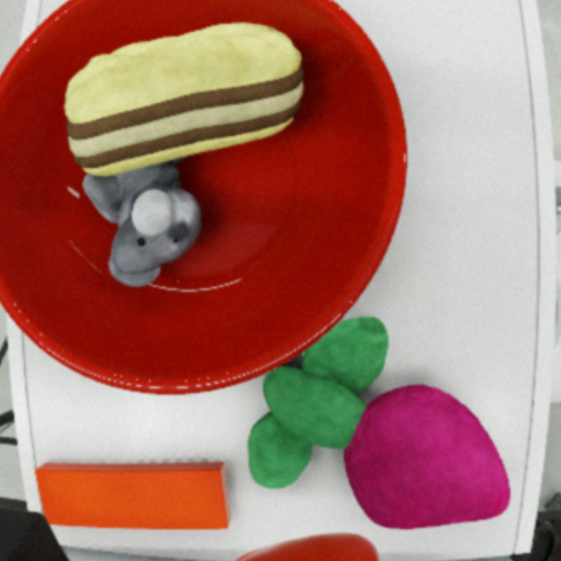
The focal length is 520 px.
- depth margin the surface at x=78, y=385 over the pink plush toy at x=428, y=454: 4 centimetres.
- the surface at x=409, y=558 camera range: 21 centimetres.
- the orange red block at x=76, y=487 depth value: 21 centimetres.
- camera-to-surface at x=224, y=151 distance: 22 centimetres.
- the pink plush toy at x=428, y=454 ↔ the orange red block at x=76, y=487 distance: 16 centimetres.
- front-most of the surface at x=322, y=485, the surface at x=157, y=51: The surface at x=157, y=51.
